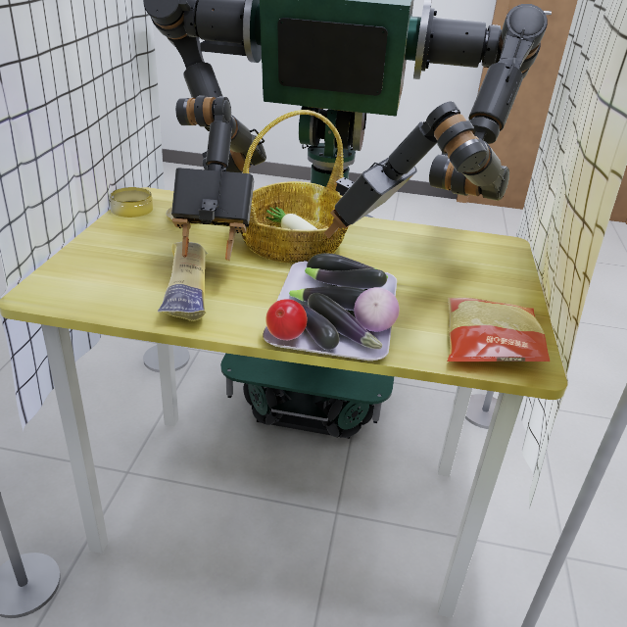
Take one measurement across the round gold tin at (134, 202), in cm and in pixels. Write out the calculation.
Physical span ≈ 9.6 cm
Edges: (109, 202), (152, 202)
Apparent span = 152 - 109 = 43 px
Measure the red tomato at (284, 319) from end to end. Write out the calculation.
Physical span ≈ 6.8 cm
Edges: (265, 319), (306, 319)
Apparent span = 306 - 265 = 41 px
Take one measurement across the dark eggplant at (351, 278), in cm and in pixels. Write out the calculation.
Physical span ≈ 14.5 cm
Edges: (312, 277), (386, 279)
Apparent span = sqrt((386 - 312)^2 + (279 - 277)^2) = 74 px
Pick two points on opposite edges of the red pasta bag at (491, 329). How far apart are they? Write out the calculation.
Physical span ≈ 16.2 cm
Edges: (448, 329), (542, 329)
Apparent span = 542 - 448 = 94 px
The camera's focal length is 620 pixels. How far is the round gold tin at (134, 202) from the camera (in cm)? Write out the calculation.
Distance = focal length * physical span / apparent span = 620 * 9.6 / 43 = 138.4 cm
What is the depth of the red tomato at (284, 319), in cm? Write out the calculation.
Distance = focal length * physical span / apparent span = 620 * 6.8 / 41 = 102.8 cm
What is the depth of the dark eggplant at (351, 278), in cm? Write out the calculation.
Distance = focal length * physical span / apparent span = 620 * 14.5 / 74 = 121.5 cm
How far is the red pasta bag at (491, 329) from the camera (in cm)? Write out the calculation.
Distance = focal length * physical span / apparent span = 620 * 16.2 / 94 = 106.9 cm
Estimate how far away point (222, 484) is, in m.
1.738
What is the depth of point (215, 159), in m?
1.148
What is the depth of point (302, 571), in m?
1.524
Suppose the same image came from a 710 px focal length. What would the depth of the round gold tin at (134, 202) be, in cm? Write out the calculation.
Distance = focal length * physical span / apparent span = 710 * 9.6 / 43 = 158.5 cm
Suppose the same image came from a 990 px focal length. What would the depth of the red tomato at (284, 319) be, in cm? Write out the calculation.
Distance = focal length * physical span / apparent span = 990 * 6.8 / 41 = 164.2 cm
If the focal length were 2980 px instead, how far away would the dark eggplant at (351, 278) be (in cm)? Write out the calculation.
Distance = focal length * physical span / apparent span = 2980 * 14.5 / 74 = 583.9 cm
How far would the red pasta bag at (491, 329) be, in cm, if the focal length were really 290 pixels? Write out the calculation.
Distance = focal length * physical span / apparent span = 290 * 16.2 / 94 = 50.0 cm
